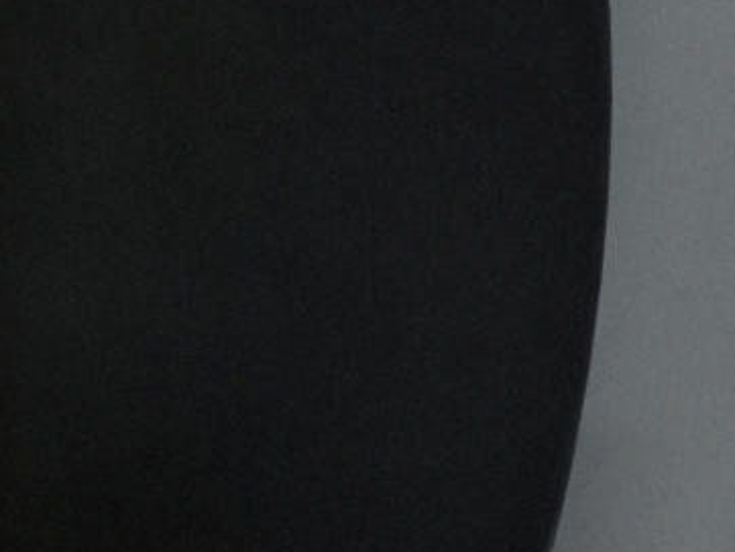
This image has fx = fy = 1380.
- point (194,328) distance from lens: 80 millimeters.
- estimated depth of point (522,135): 79 millimeters.
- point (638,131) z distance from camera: 136 millimeters.
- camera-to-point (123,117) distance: 75 millimeters.
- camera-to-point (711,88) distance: 134 millimeters.
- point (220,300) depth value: 80 millimeters.
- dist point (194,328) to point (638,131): 69 millimeters.
